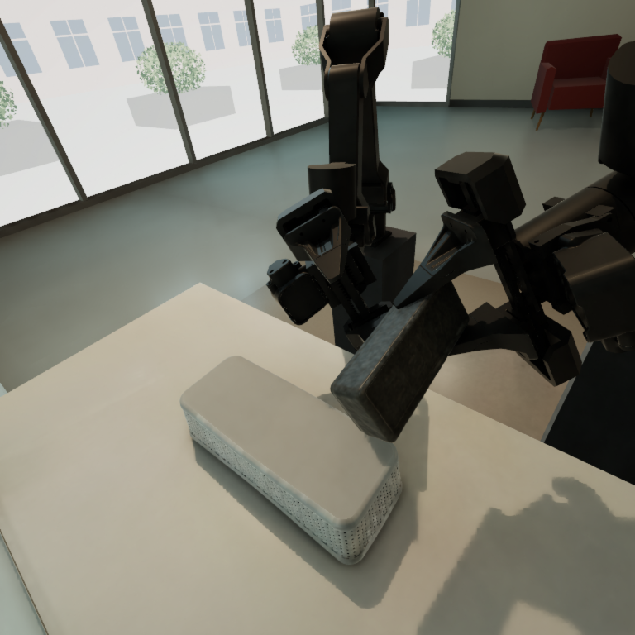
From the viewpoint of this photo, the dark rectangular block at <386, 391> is 238 millimeters away.
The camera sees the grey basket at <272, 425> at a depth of 359 millimeters.
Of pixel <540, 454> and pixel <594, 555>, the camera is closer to pixel <594, 555>.
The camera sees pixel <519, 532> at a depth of 320 millimeters.
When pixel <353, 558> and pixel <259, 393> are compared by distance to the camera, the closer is pixel <353, 558>.
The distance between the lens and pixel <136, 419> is 460 millimeters.
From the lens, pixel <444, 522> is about 332 millimeters away.
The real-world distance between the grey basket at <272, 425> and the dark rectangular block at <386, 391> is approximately 161 millimeters.
